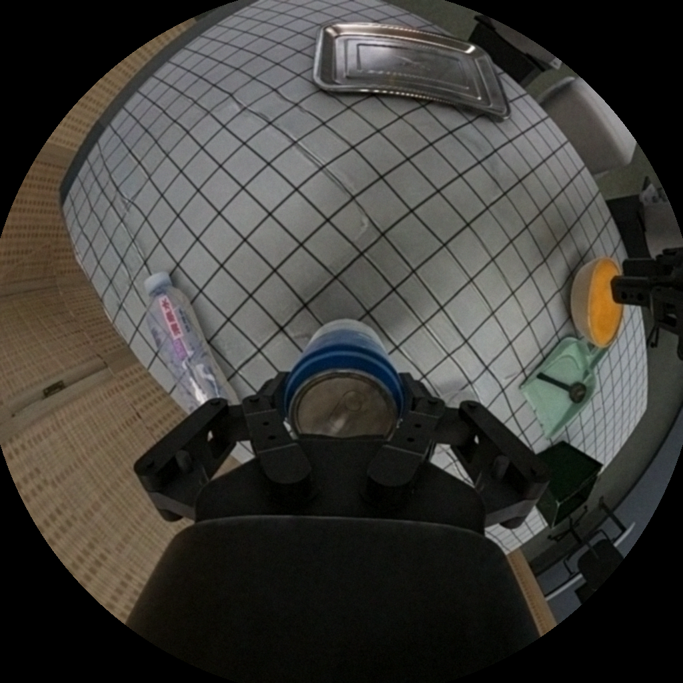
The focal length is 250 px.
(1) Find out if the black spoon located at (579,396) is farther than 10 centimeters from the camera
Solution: Yep
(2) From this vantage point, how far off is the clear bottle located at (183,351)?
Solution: 20.9 centimeters
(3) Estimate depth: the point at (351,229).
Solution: 22.8 centimeters
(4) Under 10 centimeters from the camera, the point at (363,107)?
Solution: Nope
